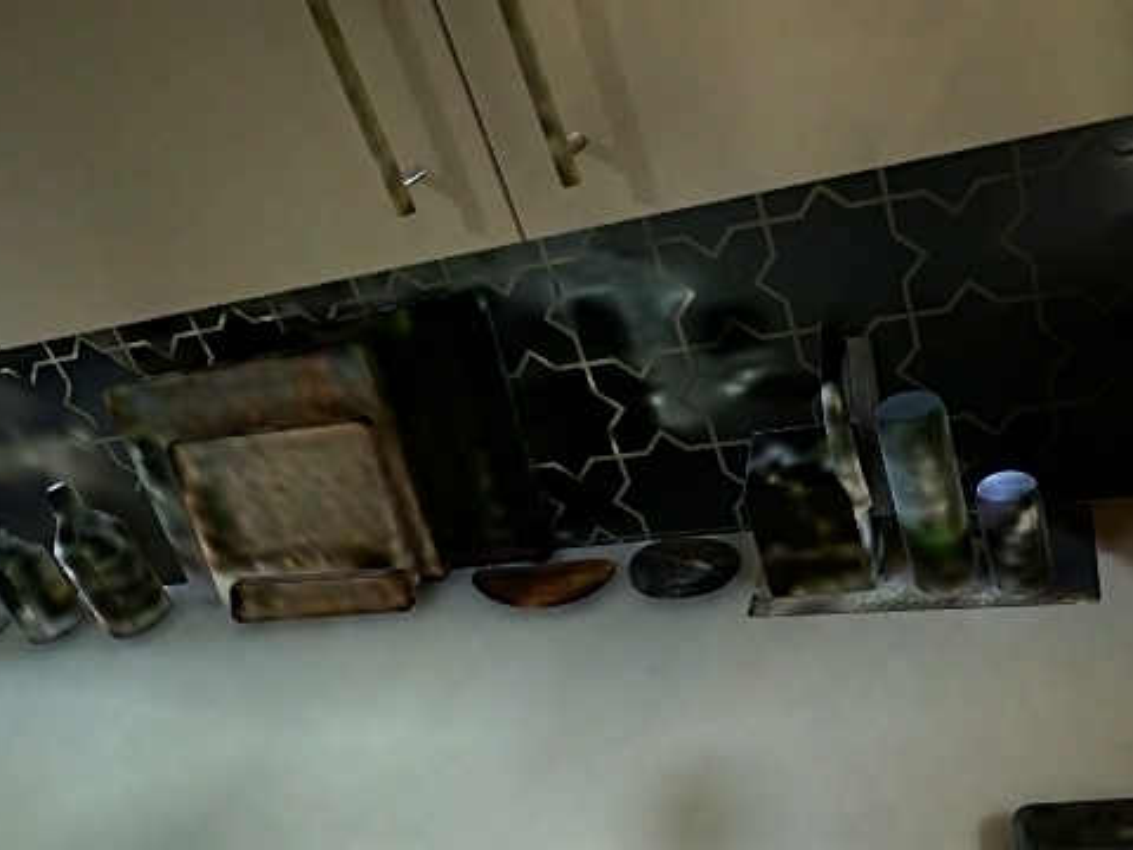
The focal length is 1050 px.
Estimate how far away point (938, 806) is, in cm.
71.9
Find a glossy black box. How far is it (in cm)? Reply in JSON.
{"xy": [813, 532], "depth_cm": 92.8}
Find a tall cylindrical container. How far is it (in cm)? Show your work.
Location: (952, 551)
Opposite edges: (905, 392), (947, 594)
Apparent size = √((947 − 905)² + (594 − 392)²) = 206 px
Physical size ≈ 18.3 cm
Distance = focal length × physical size ÷ apparent size = 1050 × 18.3 ÷ 206 = 93.3 cm
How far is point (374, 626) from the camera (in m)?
1.128
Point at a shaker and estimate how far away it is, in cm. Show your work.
Location: (997, 506)
Opposite edges: (1003, 472), (1024, 594)
Apparent size = √((1024 − 1003)² + (594 − 472)²) = 124 px
Physical size ≈ 10.4 cm
Distance = focal length × physical size ÷ apparent size = 1050 × 10.4 ÷ 124 = 88.1 cm
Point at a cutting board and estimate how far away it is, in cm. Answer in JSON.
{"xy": [161, 414], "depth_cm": 114.1}
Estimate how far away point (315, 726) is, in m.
1.001
